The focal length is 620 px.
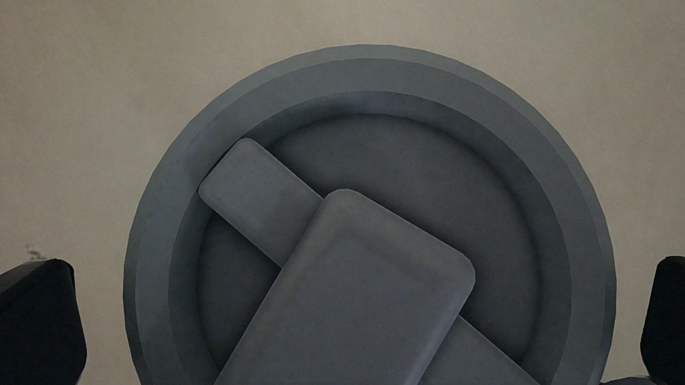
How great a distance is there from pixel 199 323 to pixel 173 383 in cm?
1.1

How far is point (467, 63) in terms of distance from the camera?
23.7 cm

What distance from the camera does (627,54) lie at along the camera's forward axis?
0.777ft

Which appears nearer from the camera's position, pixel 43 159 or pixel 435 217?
pixel 435 217

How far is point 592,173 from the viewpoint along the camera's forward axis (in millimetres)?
235

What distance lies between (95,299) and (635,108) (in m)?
0.218

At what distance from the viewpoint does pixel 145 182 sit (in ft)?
0.779

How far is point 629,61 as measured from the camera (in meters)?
0.237

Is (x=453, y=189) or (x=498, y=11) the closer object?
(x=453, y=189)

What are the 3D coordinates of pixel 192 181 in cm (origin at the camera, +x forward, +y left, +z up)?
(9.4, 2.3, 0.2)

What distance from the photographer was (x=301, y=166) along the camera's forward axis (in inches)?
4.07

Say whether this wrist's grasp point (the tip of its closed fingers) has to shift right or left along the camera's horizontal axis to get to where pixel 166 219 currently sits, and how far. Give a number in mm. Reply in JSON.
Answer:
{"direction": "left", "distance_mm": 33}

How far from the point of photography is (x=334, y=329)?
8.8cm

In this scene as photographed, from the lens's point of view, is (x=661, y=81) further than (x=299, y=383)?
Yes

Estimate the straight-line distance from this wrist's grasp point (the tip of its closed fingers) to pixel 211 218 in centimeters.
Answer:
3.2

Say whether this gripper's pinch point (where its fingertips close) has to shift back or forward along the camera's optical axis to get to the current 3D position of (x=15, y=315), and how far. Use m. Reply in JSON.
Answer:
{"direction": "back", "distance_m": 0.019}

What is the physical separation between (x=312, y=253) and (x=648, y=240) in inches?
7.43

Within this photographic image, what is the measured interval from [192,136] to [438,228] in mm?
42

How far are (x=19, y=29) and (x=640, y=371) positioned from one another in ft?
0.888

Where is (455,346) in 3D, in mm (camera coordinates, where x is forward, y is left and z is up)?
(91, -17, -23)

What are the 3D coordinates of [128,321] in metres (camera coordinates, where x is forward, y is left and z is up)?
(0.096, 0.033, -0.020)

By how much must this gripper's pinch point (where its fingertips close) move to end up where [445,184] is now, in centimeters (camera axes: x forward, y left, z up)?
(0.0, -1.1, 2.2)

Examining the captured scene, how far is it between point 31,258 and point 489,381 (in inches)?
7.97

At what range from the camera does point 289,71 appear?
0.311ft

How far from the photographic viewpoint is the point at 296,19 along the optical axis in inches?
9.40
